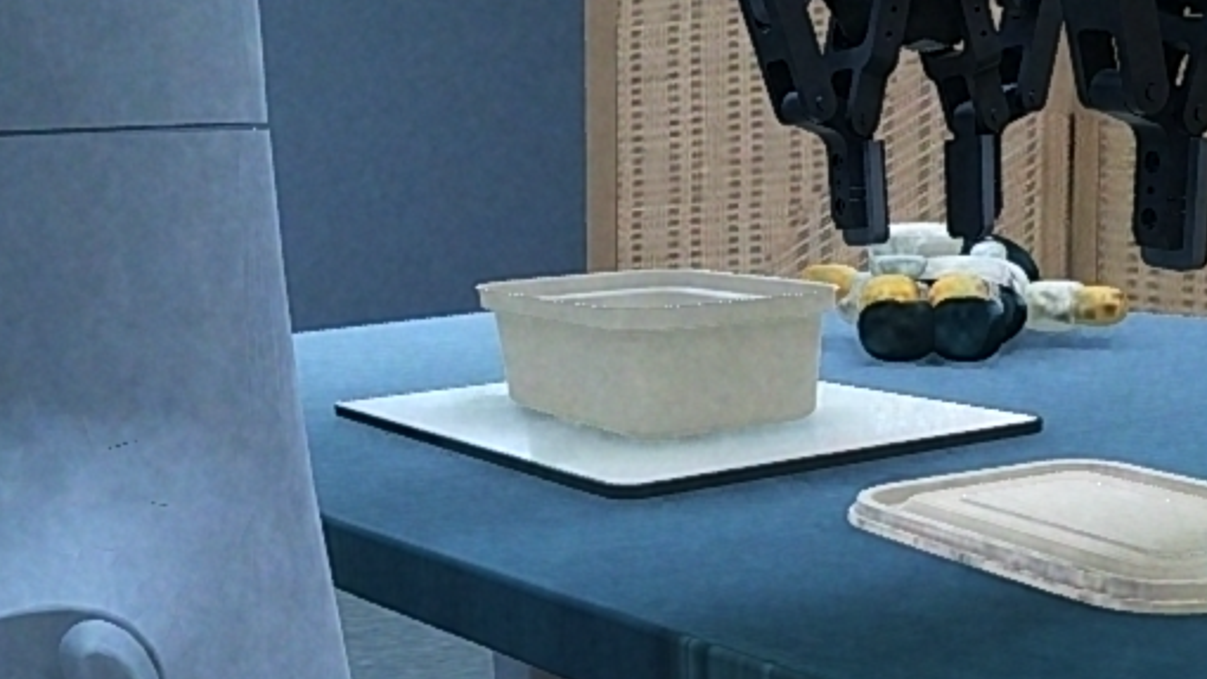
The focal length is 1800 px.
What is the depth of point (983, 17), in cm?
65.7
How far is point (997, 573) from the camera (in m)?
0.558
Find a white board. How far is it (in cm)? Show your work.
Location: (531, 434)
Opposite edges: (419, 441), (1019, 436)
Size in pixels = √((1019 - 419)² + (441 - 436)²) = 600 px
Real size ≈ 26.8 cm
Distance = focal length × real size / size in pixels = 1800 × 26.8 / 600 = 80.4 cm
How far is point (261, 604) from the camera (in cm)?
24.3
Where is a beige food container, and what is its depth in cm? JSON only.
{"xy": [633, 377], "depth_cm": 77.1}
